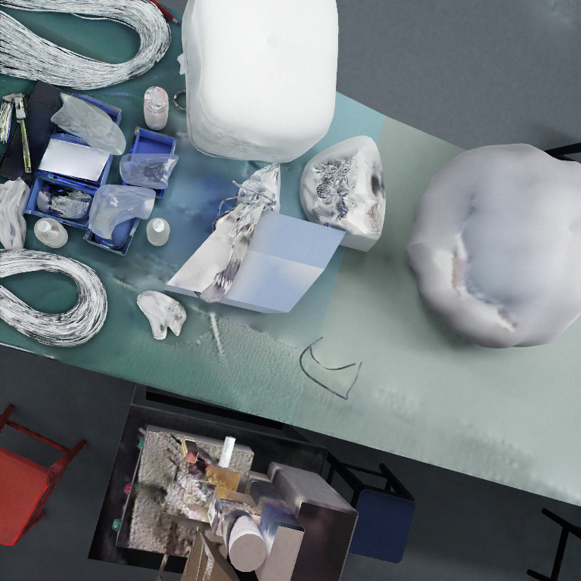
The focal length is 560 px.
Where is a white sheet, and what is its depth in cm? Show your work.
Position in the image: (65, 151)
Edges: (44, 153), (103, 166)
Apparent size = √((103 - 44)² + (166 - 153)²) = 60 px
Real size ≈ 17.3 cm
Distance = focal length · real size / apparent size = 560 · 17.3 / 60 = 161.5 cm
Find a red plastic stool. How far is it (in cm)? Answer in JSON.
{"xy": [23, 497], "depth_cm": 189.5}
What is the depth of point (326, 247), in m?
1.620
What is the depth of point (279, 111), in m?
1.450
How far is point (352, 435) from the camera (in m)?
1.891
